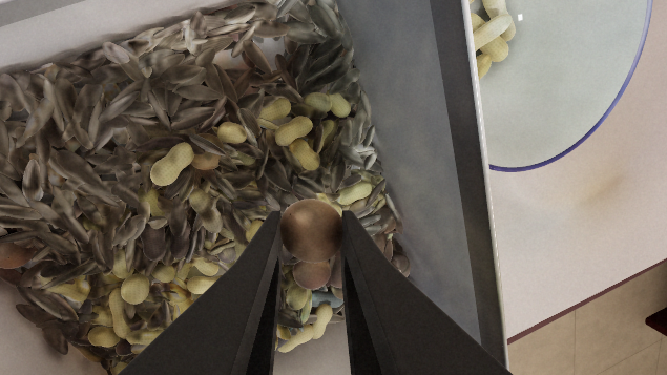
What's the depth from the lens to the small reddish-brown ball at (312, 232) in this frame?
105 millimeters
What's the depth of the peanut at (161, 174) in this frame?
161 millimeters
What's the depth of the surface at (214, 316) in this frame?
63 millimeters
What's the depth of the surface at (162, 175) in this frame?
161 millimeters
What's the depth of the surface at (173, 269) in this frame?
196 millimeters
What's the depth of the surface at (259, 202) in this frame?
207 millimeters
